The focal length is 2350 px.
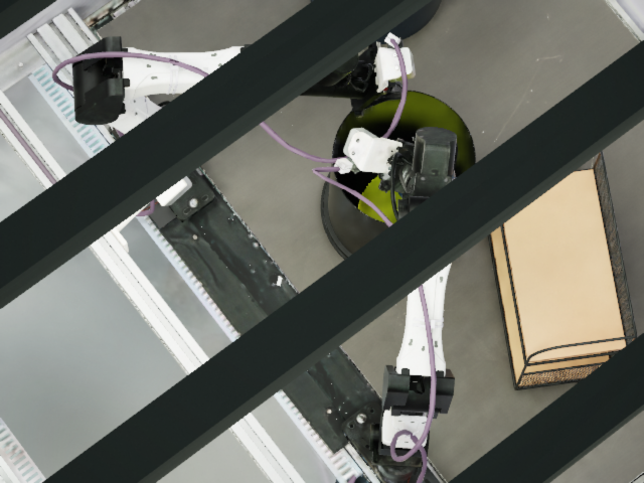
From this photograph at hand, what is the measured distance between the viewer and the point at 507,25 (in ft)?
12.701

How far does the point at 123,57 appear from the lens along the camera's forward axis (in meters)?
3.356

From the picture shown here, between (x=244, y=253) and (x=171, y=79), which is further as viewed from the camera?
(x=244, y=253)

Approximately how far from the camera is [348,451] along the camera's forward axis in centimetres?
366.3

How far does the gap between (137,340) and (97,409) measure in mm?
126

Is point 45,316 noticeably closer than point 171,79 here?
No

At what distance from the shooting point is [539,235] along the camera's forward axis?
3589 millimetres

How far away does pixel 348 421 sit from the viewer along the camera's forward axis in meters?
3.652

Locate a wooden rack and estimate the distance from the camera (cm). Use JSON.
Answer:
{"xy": [529, 254], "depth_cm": 358.1}

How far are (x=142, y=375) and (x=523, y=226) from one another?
2.105ft

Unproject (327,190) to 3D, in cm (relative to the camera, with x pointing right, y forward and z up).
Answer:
(0.9, 376.6, 8.1)

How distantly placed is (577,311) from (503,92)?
0.457 m

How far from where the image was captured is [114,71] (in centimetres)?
337.5

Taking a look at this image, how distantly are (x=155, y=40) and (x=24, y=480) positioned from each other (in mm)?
752

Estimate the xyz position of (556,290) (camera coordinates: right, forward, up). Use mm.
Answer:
(356, 3566, -74)

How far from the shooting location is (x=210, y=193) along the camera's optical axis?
3.752 metres

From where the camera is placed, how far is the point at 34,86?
382.0 centimetres

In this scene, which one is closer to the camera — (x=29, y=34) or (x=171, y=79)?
(x=171, y=79)
